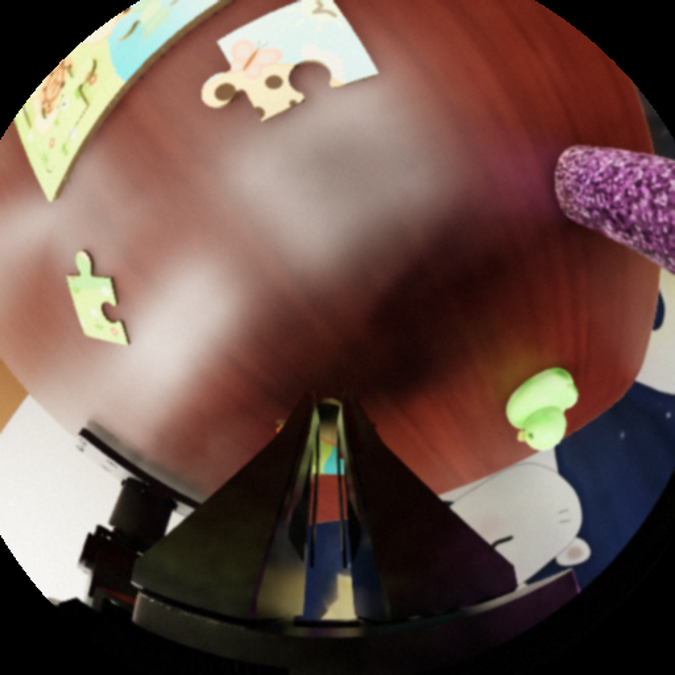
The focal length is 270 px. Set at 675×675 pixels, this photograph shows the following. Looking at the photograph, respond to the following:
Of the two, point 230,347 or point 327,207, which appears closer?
point 327,207

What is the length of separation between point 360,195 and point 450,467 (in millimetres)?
203

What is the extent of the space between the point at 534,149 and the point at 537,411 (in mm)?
134

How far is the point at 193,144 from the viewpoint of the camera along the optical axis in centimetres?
6.9

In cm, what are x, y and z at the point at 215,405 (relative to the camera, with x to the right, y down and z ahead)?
(-7.3, 4.1, 14.6)

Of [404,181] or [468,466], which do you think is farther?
[468,466]

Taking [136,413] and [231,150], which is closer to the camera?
[231,150]

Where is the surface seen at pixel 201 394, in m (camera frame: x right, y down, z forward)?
(-0.080, 0.034, 0.142)

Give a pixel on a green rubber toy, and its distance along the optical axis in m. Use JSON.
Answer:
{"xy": [534, 414], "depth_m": 0.122}

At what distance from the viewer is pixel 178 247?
0.092 metres

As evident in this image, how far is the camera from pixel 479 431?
6.27 inches

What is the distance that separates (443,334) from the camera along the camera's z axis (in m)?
0.114

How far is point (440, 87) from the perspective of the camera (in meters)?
0.058

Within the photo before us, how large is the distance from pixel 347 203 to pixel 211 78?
69 millimetres

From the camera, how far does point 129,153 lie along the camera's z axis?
0.067 m

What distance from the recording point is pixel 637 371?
132 mm

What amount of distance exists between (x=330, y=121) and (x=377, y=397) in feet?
0.412

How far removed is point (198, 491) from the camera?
23.9 centimetres
